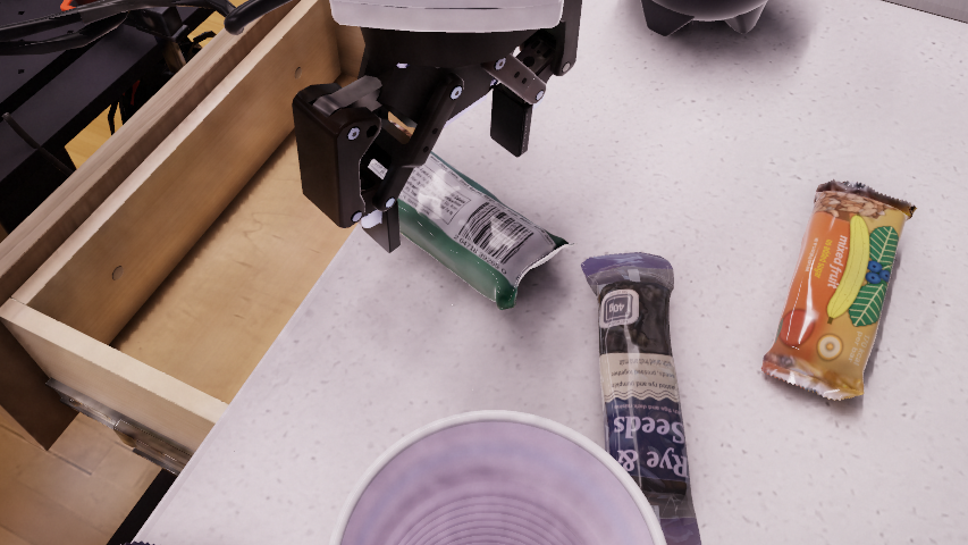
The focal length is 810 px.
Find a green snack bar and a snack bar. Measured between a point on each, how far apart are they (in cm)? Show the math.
Green snack bar: at (482, 240), depth ≈ 39.7 cm
Snack bar: at (621, 295), depth ≈ 38.7 cm
Difference across the image ≈ 7.1 cm
Depth difference = 39.7 - 38.7 = 1.0 cm
Straight-line distance = √(difference across the image² + depth difference²) = √(7.1² + 1.0²) = 7.2 cm
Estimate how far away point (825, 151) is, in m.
0.47
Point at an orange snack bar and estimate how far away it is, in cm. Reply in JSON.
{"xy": [814, 319], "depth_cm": 37.3}
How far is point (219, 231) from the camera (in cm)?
62.4
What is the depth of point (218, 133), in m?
0.59
